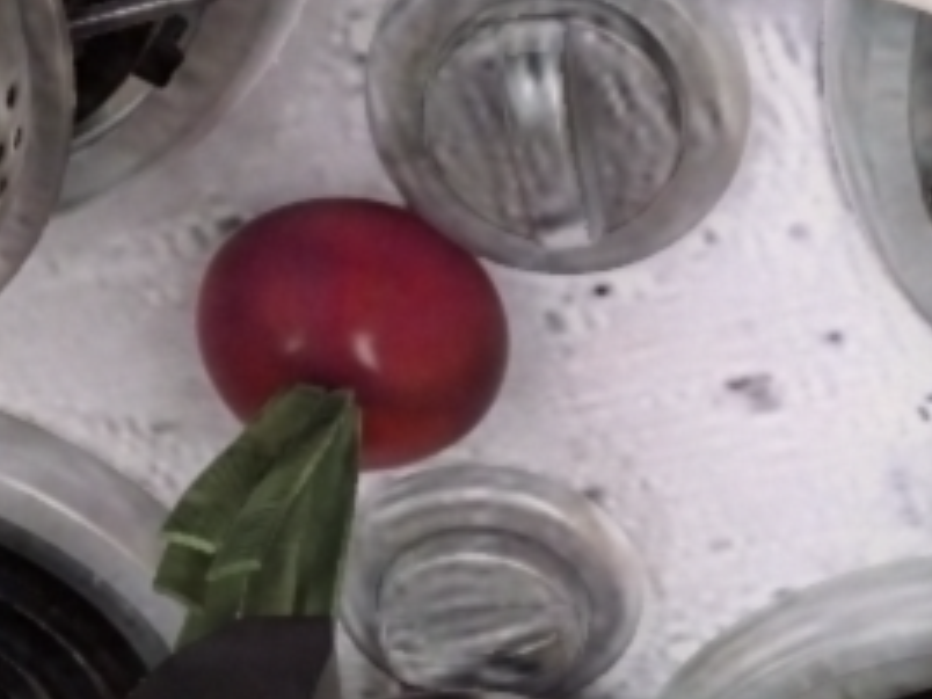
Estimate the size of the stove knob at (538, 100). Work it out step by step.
Physical span ≈ 3.6 cm
Edge pixels: (462, 24), (646, 208)
Apparent span = sqrt((646 - 462)^2 + (208 - 24)^2) = 260 px
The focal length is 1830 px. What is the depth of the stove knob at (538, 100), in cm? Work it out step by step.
Distance = focal length * physical span / apparent span = 1830 * 3.6 / 260 = 25.3 cm
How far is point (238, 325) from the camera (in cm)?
27.0
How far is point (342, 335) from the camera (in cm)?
26.5
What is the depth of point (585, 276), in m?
0.280
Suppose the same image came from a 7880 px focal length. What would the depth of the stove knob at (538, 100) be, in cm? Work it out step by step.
Distance = focal length * physical span / apparent span = 7880 * 3.6 / 260 = 109.1 cm
